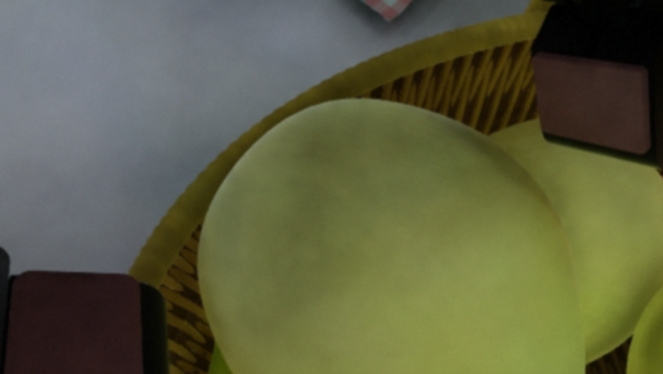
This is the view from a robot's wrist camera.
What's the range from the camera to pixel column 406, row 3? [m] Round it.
Around 0.28 m.

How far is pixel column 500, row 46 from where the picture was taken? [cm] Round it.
Around 19 cm.

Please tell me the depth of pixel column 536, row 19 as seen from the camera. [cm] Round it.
Around 19 cm.

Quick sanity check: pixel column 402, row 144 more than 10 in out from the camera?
No.

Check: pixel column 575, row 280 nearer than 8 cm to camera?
No.

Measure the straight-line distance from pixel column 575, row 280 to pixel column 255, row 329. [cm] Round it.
Around 6 cm.

